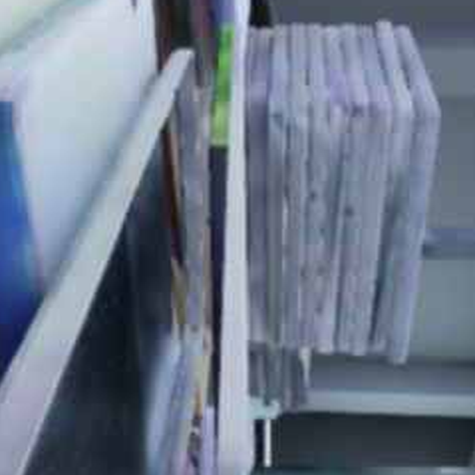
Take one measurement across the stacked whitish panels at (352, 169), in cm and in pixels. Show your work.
Actual span ≈ 24.3 cm
Edge pixels: (350, 321), (354, 29)
Span in pixels = √((354 − 350)² + (321 − 29)²) = 292 px
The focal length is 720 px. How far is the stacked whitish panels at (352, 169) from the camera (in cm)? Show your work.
Distance from the camera = focal length × actual span / span in pixels = 720 × 24.3 / 292 = 59.9 cm
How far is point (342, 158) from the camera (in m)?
0.520
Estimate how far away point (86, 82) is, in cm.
18.6
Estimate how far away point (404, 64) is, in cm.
54.6
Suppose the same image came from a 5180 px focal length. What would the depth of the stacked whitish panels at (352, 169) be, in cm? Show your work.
Distance from the camera = focal length × actual span / span in pixels = 5180 × 24.3 / 292 = 431.1 cm
